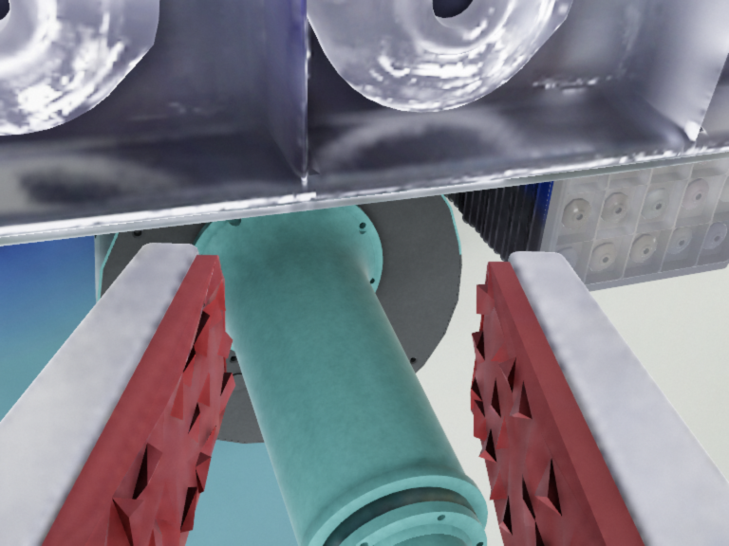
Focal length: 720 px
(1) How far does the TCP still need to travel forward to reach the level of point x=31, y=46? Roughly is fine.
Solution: 3 cm
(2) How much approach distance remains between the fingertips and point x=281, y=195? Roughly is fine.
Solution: 4 cm
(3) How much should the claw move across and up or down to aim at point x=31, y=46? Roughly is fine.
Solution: 4 cm left and 2 cm up
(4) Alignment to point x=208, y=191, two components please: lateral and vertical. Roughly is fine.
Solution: 2 cm left and 0 cm up
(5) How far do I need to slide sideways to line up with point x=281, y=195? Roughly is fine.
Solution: 1 cm left
